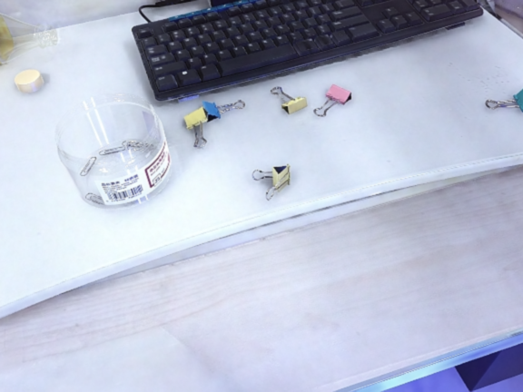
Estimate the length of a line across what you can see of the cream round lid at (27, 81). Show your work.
Real size ≈ 3.2 cm
Edge pixels: (17, 87), (40, 75)
Size in the image = sqrt((40 - 17)^2 + (87 - 75)^2) = 26 px
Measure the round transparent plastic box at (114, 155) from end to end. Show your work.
Real size ≈ 11.8 cm
Edge pixels: (95, 96), (132, 206)
Size in the image = sqrt((132 - 95)^2 + (206 - 96)^2) = 116 px
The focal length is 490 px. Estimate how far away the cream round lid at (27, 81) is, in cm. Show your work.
Distance = focal length * real size / size in the image = 490 * 3.2 / 26 = 60.3 cm
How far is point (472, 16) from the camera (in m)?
0.631
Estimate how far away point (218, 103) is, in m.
0.572
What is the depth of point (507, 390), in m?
1.110
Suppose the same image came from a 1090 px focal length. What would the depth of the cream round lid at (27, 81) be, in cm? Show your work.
Distance = focal length * real size / size in the image = 1090 * 3.2 / 26 = 134.2 cm
